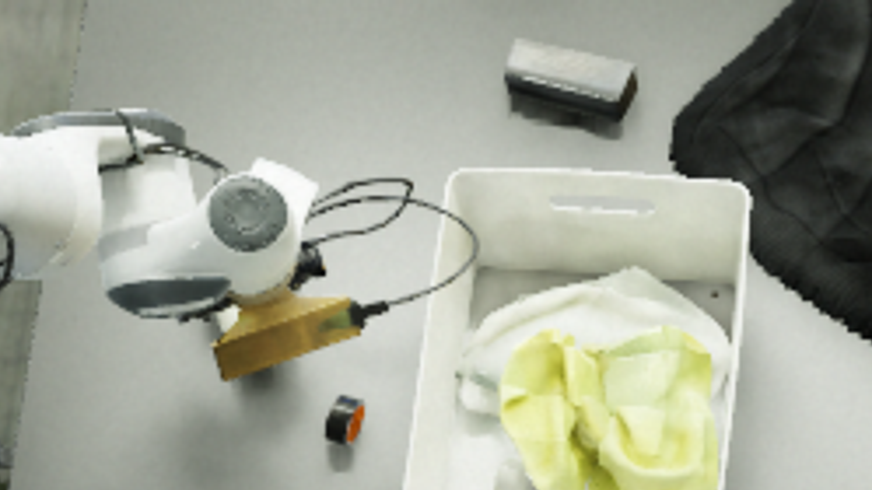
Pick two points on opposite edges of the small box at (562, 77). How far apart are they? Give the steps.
Physical size ≈ 13.4 cm
Edge pixels: (504, 63), (633, 95)
Size in the image = √((633 - 504)² + (95 - 63)²) = 133 px
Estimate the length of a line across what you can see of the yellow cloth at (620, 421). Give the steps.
Physical size ≈ 20.1 cm
Edge pixels: (501, 421), (713, 421)
Size in the image = 713 - 501 = 212 px
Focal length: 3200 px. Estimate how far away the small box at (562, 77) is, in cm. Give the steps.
Depth = focal length × physical size / size in the image = 3200 × 13.4 / 133 = 322.4 cm
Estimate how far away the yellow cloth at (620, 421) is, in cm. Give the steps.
Depth = focal length × physical size / size in the image = 3200 × 20.1 / 212 = 303.4 cm
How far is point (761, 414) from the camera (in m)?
3.084
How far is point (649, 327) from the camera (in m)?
3.082
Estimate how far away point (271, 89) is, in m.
3.304
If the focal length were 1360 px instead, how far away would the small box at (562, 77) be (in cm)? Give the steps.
Depth = focal length × physical size / size in the image = 1360 × 13.4 / 133 = 137.0 cm
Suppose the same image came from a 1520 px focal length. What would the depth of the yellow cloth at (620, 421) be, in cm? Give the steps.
Depth = focal length × physical size / size in the image = 1520 × 20.1 / 212 = 144.1 cm
